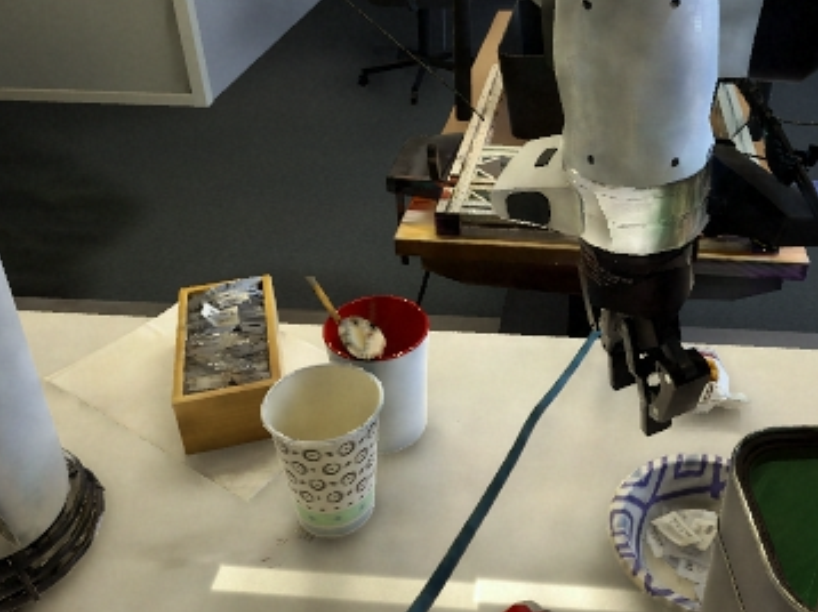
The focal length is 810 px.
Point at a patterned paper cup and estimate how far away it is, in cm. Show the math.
Position in the image: (307, 430)
Endpoints: (322, 363), (322, 536)
Size in the image = 536 - 363 = 173 px
Real size: about 13.3 cm
Distance = focal length * real size / size in the image = 810 * 13.3 / 173 = 62.3 cm
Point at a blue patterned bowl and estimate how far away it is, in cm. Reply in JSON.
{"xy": [670, 487], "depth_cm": 65.0}
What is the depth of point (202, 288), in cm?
81.4
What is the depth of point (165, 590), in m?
0.589
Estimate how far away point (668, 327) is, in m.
0.506
